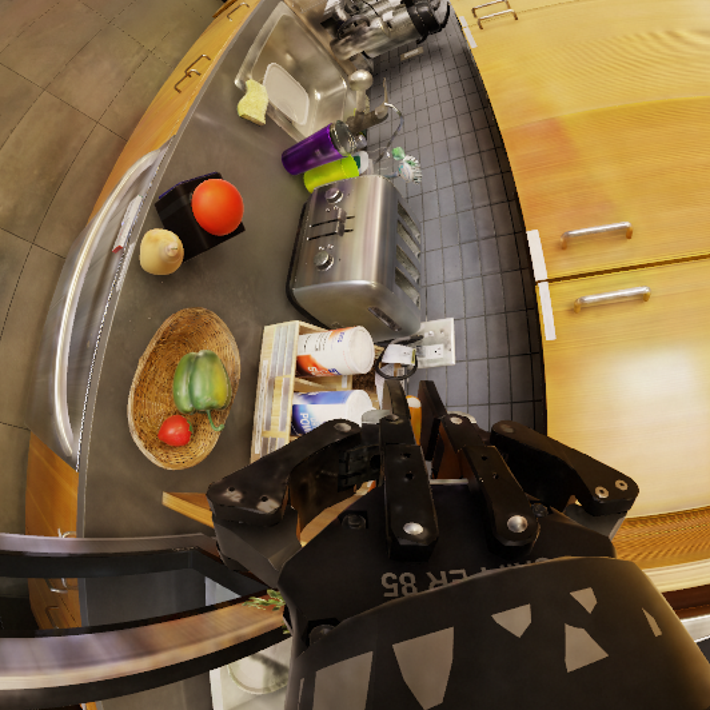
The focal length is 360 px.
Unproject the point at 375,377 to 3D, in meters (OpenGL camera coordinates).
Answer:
(0.040, -0.043, -0.705)

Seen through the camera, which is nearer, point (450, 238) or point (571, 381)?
point (571, 381)

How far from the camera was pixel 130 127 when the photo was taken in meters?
1.138

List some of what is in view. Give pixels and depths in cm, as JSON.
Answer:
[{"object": "cabinet door", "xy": [595, 160], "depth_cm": 40.4}, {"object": "silver toaster", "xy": [339, 231], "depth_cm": 65.7}, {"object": "dishwasher door", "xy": [86, 320], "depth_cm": 48.7}, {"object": "orange-topped black box", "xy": [194, 215], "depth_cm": 44.5}, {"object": "canister", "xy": [328, 347], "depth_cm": 57.0}]

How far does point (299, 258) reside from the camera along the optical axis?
0.697 m

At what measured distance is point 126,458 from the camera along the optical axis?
405 mm

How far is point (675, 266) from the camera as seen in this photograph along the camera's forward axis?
32.4 centimetres

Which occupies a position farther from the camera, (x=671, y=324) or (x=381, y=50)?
(x=381, y=50)

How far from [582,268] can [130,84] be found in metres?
1.867

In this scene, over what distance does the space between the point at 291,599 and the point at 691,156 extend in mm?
663

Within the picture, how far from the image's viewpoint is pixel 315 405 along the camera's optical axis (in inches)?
21.96

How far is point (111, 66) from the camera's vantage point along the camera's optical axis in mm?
991

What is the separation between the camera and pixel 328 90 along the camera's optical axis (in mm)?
1068

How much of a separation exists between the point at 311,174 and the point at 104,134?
3.524 ft

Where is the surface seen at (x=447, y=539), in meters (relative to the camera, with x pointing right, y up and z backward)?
(0.022, -0.044, -0.077)

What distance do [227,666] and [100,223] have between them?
726 mm

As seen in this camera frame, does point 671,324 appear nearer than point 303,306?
Yes

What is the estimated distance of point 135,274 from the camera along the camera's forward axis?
43.8 cm
